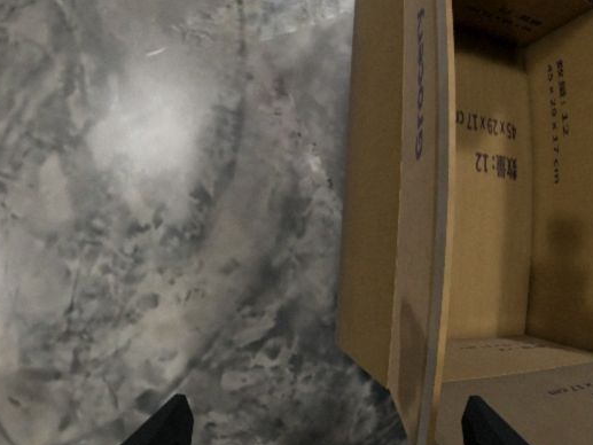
**Question:** Along the viewing direction, how far away is the surface at x=23, y=374? Answer in a sentence.
**Answer:** It's roughly 0.413 m from the lens.

**Question:** Give me the depth of the brown cardboard box at x=558, y=179. Tell me briefly.
**Answer:** 0.480 m, roughly.

**Question:** What's the distance from my viewpoint to the surface at x=259, y=385? Tell me briefly.
**Answer:** 0.462 m or so.

**Question:** What is the depth value of the surface at x=60, y=429? Tell me briefly.
**Answer:** Approximately 0.416 m.

**Question:** I'm wondering how far the brown cardboard box at x=558, y=179 is from the surface at x=259, y=385. Tell me briefly.
**Answer:** About 0.469 m.

